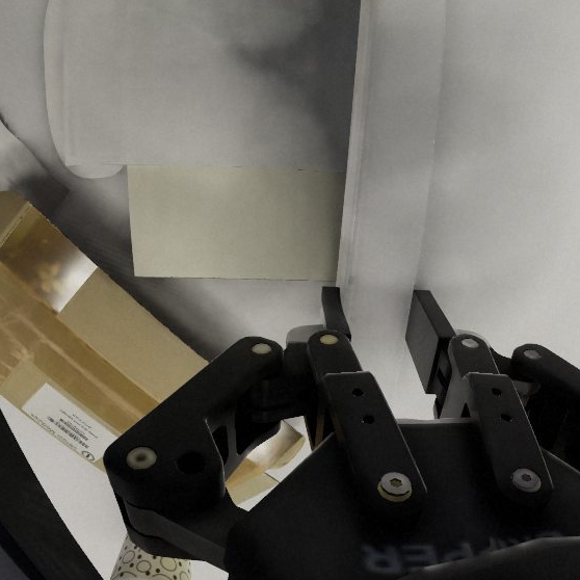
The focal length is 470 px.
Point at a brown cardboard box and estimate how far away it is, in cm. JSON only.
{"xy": [32, 358], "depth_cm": 29.4}
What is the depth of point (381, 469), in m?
0.078
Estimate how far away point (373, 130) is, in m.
0.140
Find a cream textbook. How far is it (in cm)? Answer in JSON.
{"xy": [177, 241], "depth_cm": 28.5}
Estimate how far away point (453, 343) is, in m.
0.127
